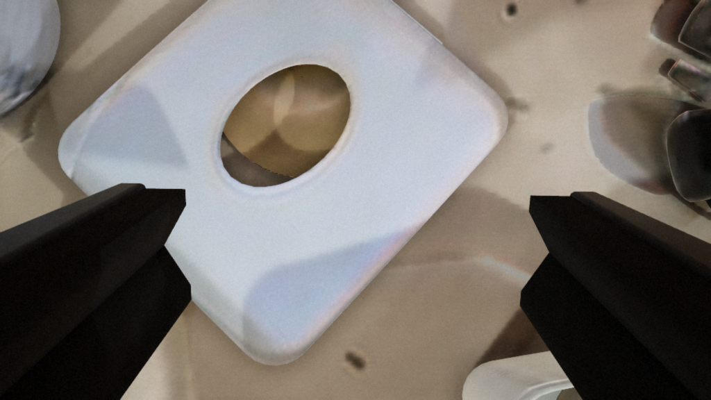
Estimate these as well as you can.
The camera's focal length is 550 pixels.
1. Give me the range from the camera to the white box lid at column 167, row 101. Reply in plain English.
Close to 19.7 cm.
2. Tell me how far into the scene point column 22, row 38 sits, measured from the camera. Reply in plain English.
The depth is 20.1 cm.
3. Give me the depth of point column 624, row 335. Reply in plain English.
Around 7.2 cm.
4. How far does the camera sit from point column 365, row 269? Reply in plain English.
Roughly 19.0 cm from the viewpoint.
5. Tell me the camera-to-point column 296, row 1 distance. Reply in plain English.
Estimated at 20.8 cm.
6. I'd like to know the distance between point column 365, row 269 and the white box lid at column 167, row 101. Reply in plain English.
Estimated: 9.3 cm.
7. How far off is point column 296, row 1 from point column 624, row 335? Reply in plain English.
My estimate is 17.5 cm.
